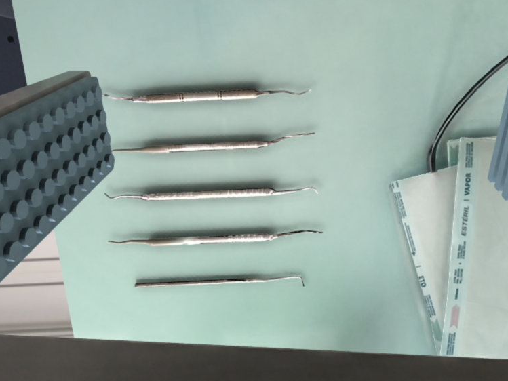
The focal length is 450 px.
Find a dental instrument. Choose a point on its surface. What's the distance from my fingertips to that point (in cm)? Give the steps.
Where the fingertips would meet: at (300, 109), depth ≈ 11.2 cm
Dental instrument: at (235, 93), depth ≈ 34.8 cm
Ahead = object depth − fingertip depth = 34.8 − 11.2 = 23.6 cm
Right of the fingertips ≈ -4.0 cm
Down from the fingertips ≈ -5.8 cm
Straight-line distance = √(ahead² + right² + down²) = √(23.6² + (-4.0)² + (-5.8)²) = 24.6 cm
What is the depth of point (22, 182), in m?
0.07
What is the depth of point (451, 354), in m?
0.38
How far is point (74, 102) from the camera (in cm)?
8.7
